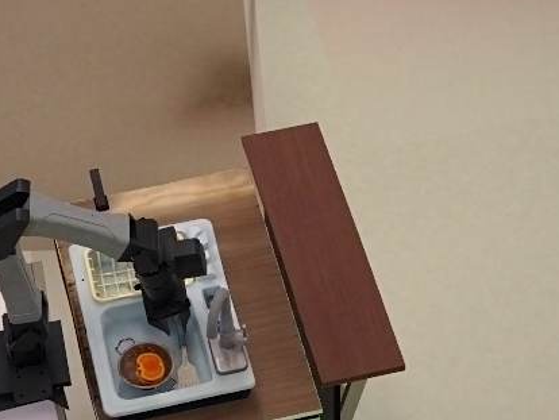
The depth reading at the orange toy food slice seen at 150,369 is 341 cm.
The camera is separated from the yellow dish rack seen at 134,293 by 348 cm.
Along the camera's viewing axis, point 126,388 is 343 cm out.
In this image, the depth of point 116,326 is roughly 351 cm.
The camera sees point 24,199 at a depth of 319 cm.
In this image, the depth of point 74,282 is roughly 352 cm.
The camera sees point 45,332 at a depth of 341 cm.
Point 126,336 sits 350 cm from the camera.
